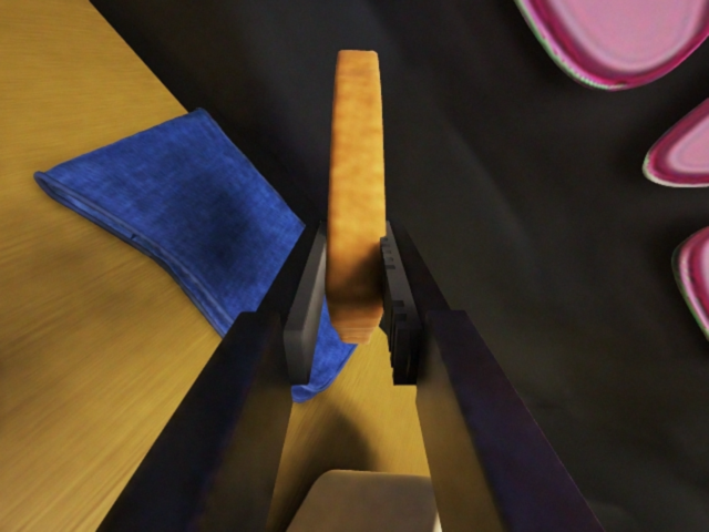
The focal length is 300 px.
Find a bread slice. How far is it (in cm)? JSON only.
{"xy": [360, 277], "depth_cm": 7.5}
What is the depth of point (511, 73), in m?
0.173
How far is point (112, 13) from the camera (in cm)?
42.8
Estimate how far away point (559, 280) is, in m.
0.269
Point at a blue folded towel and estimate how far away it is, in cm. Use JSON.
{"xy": [173, 221], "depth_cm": 30.1}
